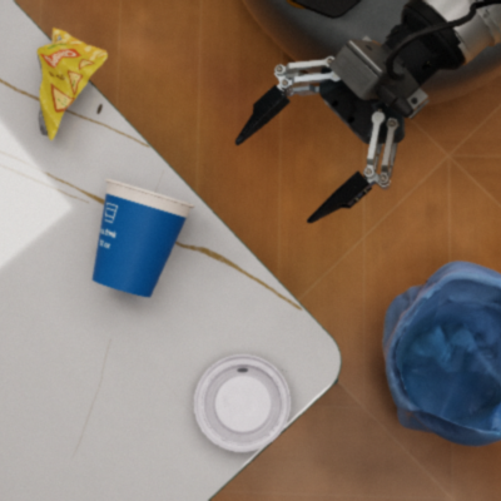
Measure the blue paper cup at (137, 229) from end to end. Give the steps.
Actual size ≈ 9.6 cm
Edges: (119, 290), (150, 191)
Apparent size = √((150 - 119)² + (290 - 191)²) = 104 px
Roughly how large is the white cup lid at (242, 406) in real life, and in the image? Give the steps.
Actual size ≈ 9.1 cm
Edges: (242, 354), (242, 452)
Apparent size = 452 - 354 = 98 px
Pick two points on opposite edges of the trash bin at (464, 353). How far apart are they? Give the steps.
Actual size ≈ 26.2 cm
Edges: (446, 264), (494, 443)
Apparent size = √((494 - 446)² + (443 - 264)²) = 185 px
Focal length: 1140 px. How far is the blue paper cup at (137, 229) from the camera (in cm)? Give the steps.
Depth = focal length · actual size / apparent size = 1140 · 9.6 / 104 = 105.2 cm
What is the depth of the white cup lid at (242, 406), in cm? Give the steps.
Depth = focal length · actual size / apparent size = 1140 · 9.1 / 98 = 105.9 cm
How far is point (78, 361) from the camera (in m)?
1.103
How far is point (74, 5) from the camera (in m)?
1.963
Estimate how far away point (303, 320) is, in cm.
109.6
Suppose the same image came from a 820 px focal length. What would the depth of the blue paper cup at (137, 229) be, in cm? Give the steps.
Depth = focal length · actual size / apparent size = 820 · 9.6 / 104 = 75.7 cm
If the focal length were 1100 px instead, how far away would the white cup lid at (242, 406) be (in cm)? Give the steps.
Depth = focal length · actual size / apparent size = 1100 · 9.1 / 98 = 102.1 cm
